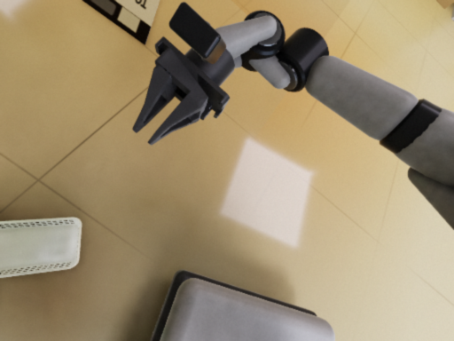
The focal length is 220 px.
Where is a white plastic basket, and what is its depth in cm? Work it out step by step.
Position in the image: (40, 246)
Opposite edges: (39, 219), (42, 272)
Apparent size = sqrt((42 - 39)^2 + (272 - 219)^2) = 53 px
True size ≈ 13.1 cm
Distance = focal length * true size / apparent size = 220 * 13.1 / 53 = 54.4 cm
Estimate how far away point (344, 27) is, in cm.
147.0
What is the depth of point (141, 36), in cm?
88.2
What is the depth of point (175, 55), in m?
0.251
